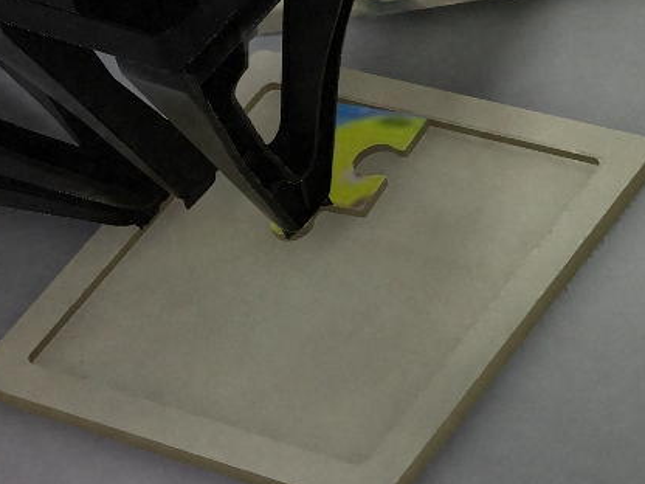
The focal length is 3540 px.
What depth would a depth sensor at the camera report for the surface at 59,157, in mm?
About 757 mm.
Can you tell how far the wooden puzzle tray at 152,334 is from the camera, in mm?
About 736 mm.
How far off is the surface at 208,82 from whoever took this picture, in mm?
About 677 mm.
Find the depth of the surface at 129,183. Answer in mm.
About 759 mm.
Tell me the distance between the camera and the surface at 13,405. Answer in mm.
About 735 mm.
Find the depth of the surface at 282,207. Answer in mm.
About 725 mm.
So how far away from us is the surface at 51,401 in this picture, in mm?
About 726 mm.
